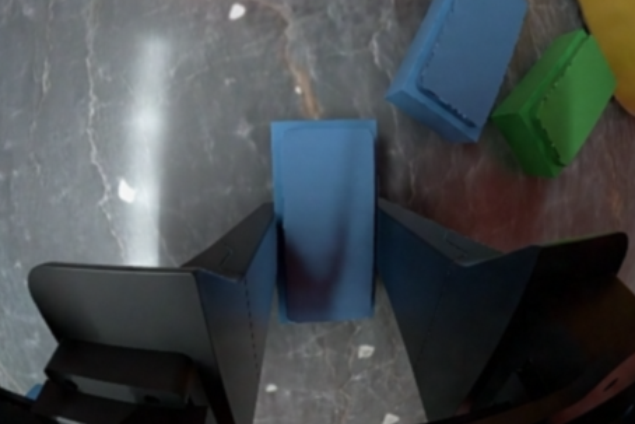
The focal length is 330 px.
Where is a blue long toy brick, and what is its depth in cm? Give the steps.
Position in the image: (341, 156)
Endpoints: (323, 120), (329, 321)
Size in the image = √((329 − 323)² + (321 − 120)²) = 201 px
True size ≈ 6.1 cm
Depth = focal length × true size ÷ size in the image = 330 × 6.1 ÷ 201 = 10.0 cm
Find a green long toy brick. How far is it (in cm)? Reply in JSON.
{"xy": [576, 59], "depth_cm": 8.5}
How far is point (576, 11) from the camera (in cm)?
10.3
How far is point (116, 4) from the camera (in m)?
0.11
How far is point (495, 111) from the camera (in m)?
0.11
